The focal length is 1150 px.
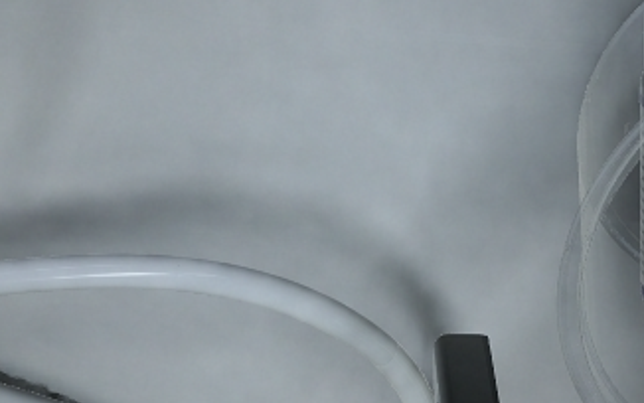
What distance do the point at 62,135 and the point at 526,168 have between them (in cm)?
12.0

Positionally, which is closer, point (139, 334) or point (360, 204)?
point (360, 204)

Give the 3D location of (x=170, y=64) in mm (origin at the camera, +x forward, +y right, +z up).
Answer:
(289, -37, 34)

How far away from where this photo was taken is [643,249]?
28.1 centimetres

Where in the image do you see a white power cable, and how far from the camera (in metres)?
(8, 279), 0.267 metres

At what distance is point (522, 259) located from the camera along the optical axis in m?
0.306

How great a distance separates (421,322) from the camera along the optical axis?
1.049 feet

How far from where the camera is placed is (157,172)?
0.305 meters

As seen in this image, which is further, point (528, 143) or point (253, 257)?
point (253, 257)

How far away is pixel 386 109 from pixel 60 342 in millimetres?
122

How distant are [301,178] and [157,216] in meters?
0.042

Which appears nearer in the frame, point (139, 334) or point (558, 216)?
point (558, 216)

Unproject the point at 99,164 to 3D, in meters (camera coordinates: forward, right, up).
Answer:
(0.305, -0.058, 0.010)

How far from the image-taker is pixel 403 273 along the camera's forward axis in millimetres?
312

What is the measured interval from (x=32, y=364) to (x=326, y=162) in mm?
113

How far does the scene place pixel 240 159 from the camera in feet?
0.984

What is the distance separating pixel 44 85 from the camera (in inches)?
11.63

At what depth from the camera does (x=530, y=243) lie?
303mm
